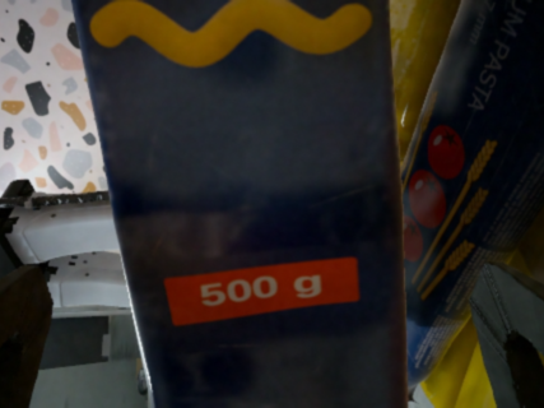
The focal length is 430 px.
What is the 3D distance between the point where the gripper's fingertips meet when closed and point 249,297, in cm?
1.5

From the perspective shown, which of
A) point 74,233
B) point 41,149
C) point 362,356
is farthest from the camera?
point 41,149

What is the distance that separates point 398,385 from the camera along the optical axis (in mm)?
118

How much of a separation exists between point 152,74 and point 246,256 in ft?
0.155

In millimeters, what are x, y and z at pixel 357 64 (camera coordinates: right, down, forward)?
(19, -30, 96)

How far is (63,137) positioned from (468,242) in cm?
75.0

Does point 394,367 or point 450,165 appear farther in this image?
point 450,165

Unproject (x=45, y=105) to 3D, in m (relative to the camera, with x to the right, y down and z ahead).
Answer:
(-0.395, -0.172, 0.736)

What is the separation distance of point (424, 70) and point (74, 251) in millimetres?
371

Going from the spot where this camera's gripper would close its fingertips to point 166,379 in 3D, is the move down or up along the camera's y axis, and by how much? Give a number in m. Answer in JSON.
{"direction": "down", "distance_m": 0.028}

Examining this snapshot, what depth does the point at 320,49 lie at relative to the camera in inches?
3.73

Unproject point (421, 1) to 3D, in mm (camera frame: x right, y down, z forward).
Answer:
(70, -95, 207)

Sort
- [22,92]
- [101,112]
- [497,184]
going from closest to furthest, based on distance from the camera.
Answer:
[101,112] < [497,184] < [22,92]

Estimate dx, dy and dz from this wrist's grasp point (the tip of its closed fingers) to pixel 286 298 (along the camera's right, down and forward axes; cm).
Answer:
(0.6, 0.7, 1.5)

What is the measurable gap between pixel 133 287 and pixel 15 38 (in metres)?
0.752

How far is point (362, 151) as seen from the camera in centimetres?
10.0

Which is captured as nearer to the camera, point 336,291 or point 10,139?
point 336,291

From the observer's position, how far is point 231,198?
4.02 inches

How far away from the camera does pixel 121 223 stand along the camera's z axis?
0.099 metres

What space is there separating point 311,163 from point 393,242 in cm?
2.8

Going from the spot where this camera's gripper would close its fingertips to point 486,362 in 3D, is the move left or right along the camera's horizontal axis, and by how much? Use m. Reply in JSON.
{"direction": "right", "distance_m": 0.047}

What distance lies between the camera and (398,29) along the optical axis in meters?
0.229

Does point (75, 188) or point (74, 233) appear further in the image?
point (75, 188)

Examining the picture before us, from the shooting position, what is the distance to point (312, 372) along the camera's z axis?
11.5 cm

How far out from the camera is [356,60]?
3.76 inches

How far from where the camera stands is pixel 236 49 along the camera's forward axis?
0.308 feet

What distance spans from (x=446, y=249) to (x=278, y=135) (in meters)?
0.135
